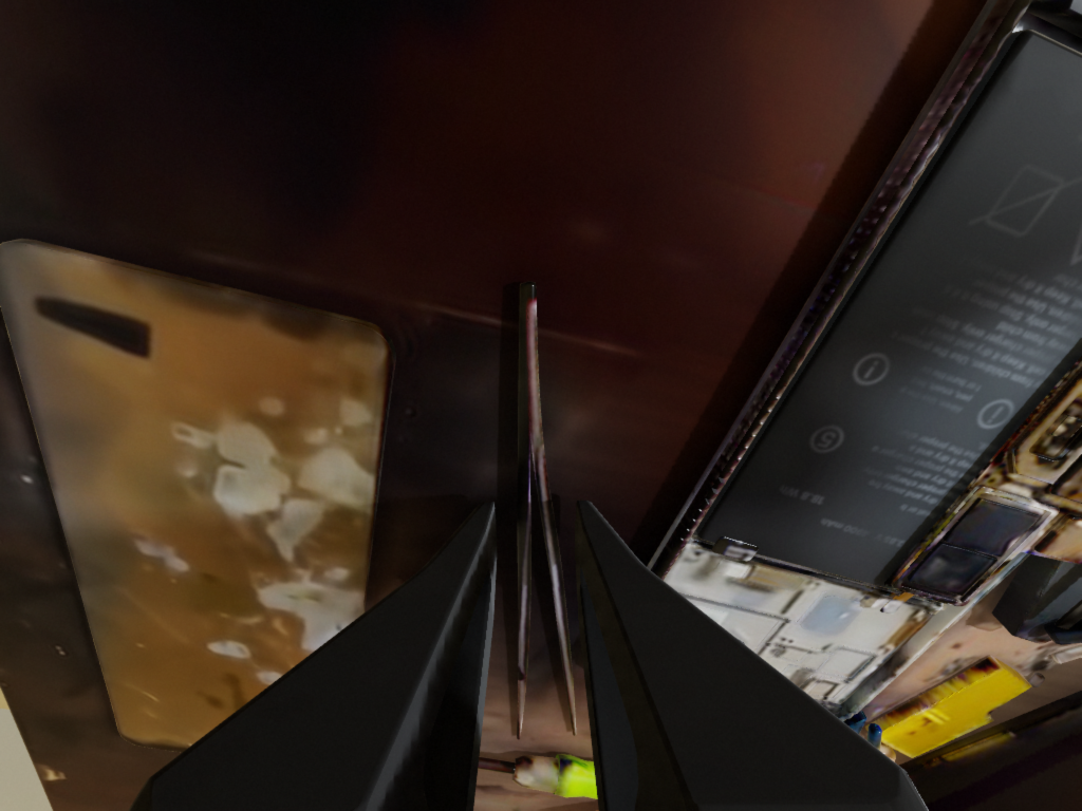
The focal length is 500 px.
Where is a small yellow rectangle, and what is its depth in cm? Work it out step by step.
Pixel: (940, 719)
Endpoints: (888, 746), (1019, 673)
Span in the image = sqrt((1019 - 888)^2 + (746 - 673)^2) = 150 px
Real span: about 4.5 cm
Depth = focal length * real span / span in the image = 500 * 4.5 / 150 = 15.0 cm
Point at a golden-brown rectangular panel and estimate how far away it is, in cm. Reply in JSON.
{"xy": [265, 433], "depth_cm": 10.6}
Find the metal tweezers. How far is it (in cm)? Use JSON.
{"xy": [527, 387], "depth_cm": 9.9}
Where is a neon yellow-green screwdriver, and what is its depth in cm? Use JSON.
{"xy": [579, 776], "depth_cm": 16.3}
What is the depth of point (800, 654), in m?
0.138
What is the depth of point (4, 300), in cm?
9.3
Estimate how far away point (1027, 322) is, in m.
0.089
